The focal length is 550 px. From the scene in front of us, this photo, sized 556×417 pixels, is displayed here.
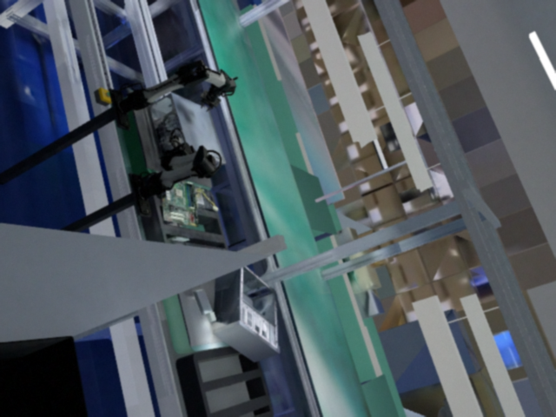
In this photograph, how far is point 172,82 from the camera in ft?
8.578

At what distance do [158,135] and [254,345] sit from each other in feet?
3.947

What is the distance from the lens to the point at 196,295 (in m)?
2.669

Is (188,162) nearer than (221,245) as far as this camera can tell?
Yes

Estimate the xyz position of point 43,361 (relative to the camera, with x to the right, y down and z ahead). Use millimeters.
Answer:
(-773, 505, 1820)

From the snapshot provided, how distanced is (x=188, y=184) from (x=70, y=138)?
0.631 metres

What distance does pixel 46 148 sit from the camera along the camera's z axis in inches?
113.18

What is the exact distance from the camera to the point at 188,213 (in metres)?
2.865

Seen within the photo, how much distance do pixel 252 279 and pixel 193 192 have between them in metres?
0.567

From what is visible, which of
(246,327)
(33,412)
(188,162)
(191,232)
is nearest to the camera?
(33,412)

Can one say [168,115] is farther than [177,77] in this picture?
Yes

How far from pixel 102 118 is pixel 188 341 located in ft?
3.818

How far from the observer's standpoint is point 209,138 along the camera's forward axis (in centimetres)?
312.2

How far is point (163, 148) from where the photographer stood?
2921 mm

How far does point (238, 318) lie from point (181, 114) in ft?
3.649

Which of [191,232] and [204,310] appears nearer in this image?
[204,310]

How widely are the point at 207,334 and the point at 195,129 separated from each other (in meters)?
1.101

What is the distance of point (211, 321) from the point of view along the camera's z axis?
8.839ft

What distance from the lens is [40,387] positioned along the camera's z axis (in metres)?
1.810

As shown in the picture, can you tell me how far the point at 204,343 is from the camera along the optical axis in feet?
8.555

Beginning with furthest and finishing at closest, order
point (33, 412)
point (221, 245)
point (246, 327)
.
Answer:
point (221, 245)
point (246, 327)
point (33, 412)

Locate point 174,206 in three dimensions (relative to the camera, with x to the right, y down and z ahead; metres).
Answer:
(-0.526, -0.011, 2.804)

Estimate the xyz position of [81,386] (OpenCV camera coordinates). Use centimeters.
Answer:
(-61.7, 55.7, 173.4)
